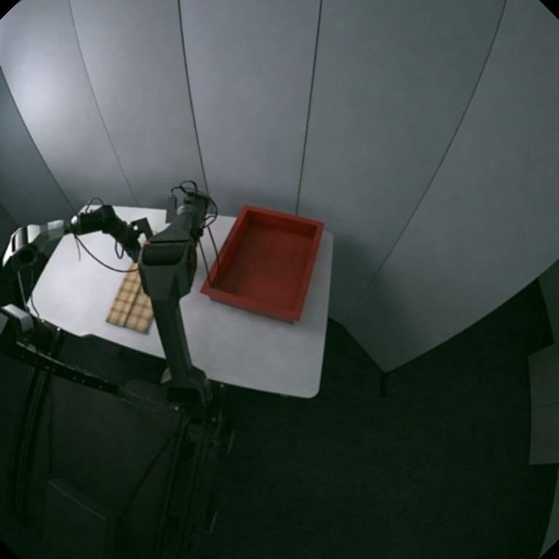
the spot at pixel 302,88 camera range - 24.1 inches
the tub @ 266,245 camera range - 36.4 inches
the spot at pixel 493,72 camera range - 11.9 inches
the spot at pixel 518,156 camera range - 14.6 inches
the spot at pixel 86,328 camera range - 28.8 inches
